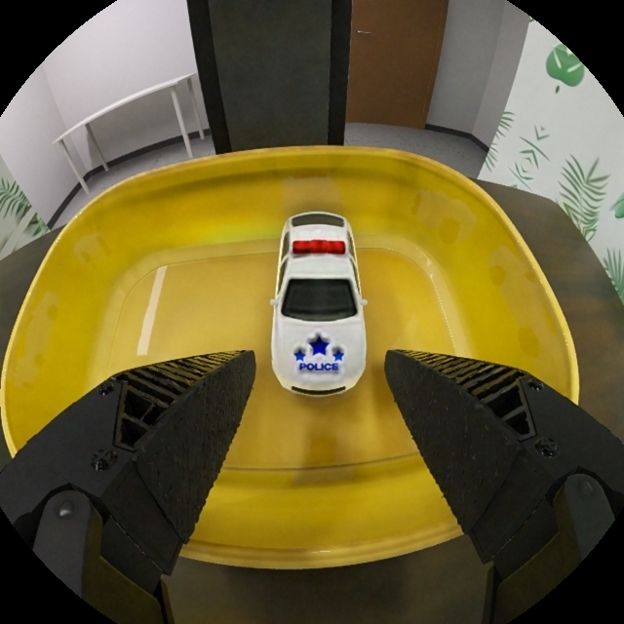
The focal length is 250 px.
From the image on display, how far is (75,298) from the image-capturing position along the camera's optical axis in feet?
0.342

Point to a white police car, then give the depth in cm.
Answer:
(303,364), 10.0 cm

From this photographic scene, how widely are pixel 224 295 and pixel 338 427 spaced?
96 millimetres

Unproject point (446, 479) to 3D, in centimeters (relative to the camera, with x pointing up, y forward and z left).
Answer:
(-3.9, 4.4, -3.1)

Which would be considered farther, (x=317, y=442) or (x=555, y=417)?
(x=317, y=442)

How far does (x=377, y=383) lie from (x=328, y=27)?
0.284 metres

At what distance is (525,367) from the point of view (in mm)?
81

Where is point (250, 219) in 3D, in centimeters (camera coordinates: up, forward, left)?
(5.7, 14.7, 3.8)

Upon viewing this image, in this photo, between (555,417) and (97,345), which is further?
(97,345)

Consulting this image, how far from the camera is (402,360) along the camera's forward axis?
78 mm

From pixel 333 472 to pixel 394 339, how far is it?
0.073 m

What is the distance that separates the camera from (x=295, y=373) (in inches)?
3.94

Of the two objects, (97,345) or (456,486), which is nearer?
(456,486)

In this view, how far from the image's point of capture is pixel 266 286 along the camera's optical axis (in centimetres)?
14.6

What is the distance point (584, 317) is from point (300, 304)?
0.260m

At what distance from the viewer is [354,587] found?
0.218ft

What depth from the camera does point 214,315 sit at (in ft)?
0.448

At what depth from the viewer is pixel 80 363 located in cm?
10.2
